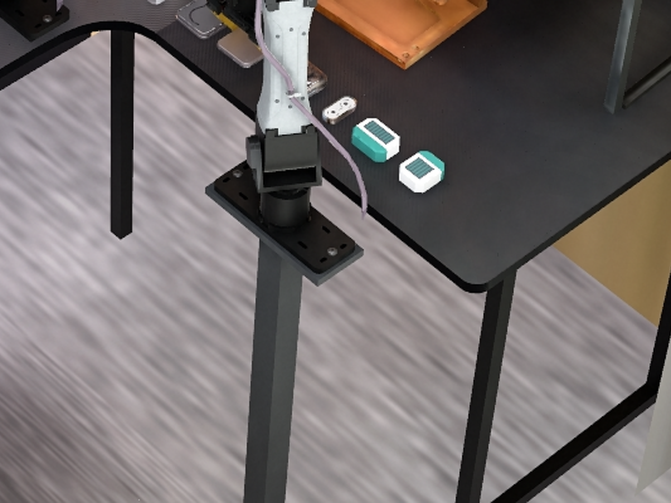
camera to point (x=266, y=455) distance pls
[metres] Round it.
4.0 m
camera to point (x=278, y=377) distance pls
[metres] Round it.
3.9 m
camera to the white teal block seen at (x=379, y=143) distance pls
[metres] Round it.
3.8 m
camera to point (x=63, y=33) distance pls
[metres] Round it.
3.9 m
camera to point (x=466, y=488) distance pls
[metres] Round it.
4.2 m
